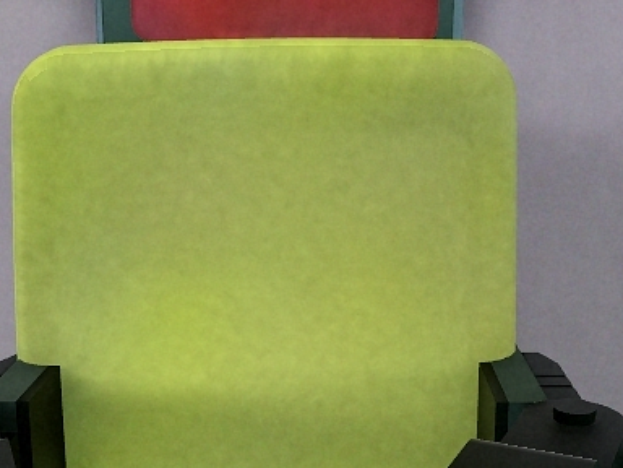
- Would the point at (x=262, y=215) be more than 200 millimeters from the camera in this shot? Return a boolean.
- false
- Does the camera see the point at (x=422, y=69) from a shorter distance than the point at (x=547, y=229)? Return a boolean.
- true
- How much distance separates the camera from the point at (x=114, y=137)?
- around 126 millimeters
- What is the distance between the camera and the point at (x=203, y=280)?
- around 130 millimeters
